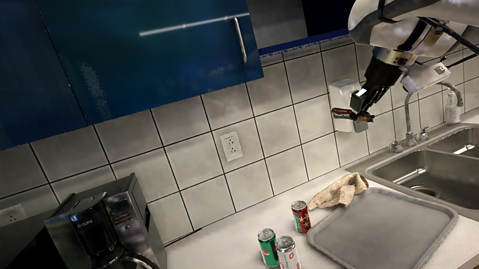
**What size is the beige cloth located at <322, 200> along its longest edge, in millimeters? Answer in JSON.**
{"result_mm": 225}

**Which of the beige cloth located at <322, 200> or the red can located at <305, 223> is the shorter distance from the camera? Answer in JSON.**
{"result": "red can"}

